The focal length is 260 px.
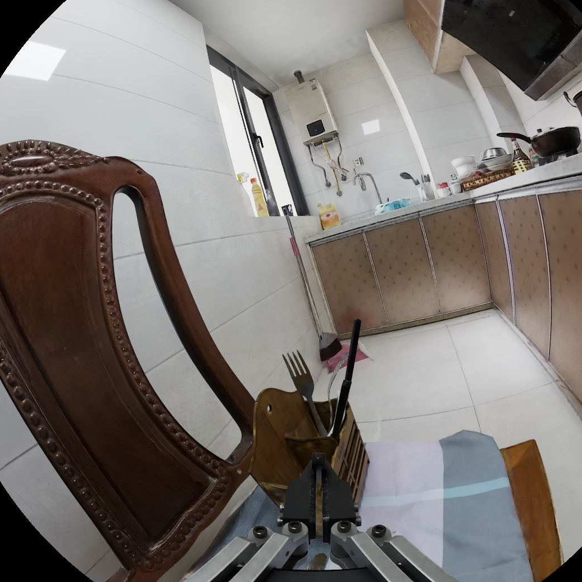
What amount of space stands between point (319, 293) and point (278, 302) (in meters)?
0.599

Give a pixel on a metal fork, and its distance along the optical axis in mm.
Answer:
[305, 383], 325 mm

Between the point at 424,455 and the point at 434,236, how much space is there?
145.9 cm

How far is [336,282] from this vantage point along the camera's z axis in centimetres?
176.9

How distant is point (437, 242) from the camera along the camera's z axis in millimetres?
1428

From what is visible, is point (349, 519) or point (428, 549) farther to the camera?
point (428, 549)

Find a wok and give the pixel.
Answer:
[550, 137]

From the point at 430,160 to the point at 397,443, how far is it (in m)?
1.797

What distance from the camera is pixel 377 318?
172.1cm

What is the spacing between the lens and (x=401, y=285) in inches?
62.78

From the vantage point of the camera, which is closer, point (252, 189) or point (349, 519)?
point (349, 519)

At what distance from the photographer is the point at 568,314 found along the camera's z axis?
1.586ft

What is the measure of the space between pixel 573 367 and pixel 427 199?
1.331 metres

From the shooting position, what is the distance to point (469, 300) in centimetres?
142.7

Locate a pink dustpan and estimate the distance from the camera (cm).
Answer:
[330,355], 154.8 cm

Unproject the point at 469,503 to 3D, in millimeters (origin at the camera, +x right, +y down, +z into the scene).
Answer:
(194, 250, 174)

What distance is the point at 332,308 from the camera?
6.014 feet

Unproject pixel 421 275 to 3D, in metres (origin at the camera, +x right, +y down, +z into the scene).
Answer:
(0.838, -0.096, 1.525)

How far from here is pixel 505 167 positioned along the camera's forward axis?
94.0 centimetres

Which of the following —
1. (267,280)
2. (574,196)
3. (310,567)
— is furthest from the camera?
(267,280)
